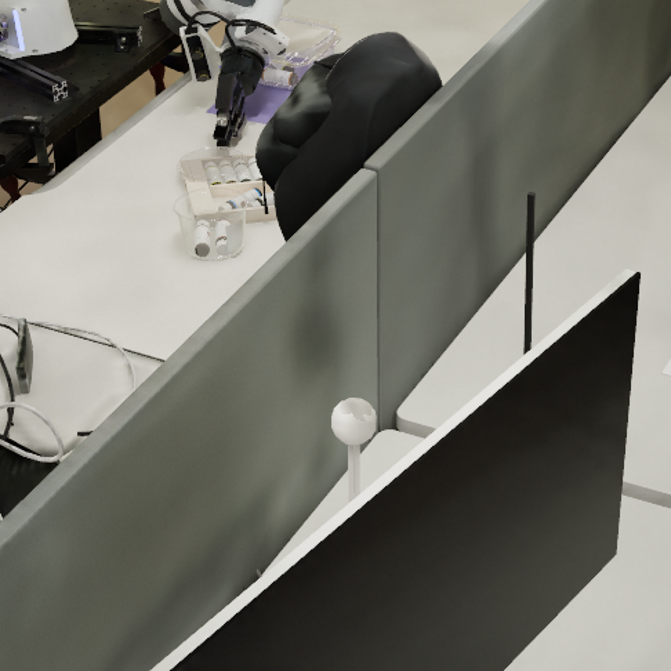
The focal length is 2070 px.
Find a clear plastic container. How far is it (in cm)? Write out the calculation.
Position in the image: (220, 228)
Opposite edges: (179, 223), (245, 223)
Apparent size = 245 - 179 = 66 px
Physical size ~ 10.1 cm
Depth = focal length * physical size / apparent size = 2070 * 10.1 / 66 = 316.8 cm
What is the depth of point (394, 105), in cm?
268.8
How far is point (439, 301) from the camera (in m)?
2.919
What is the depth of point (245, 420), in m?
2.417
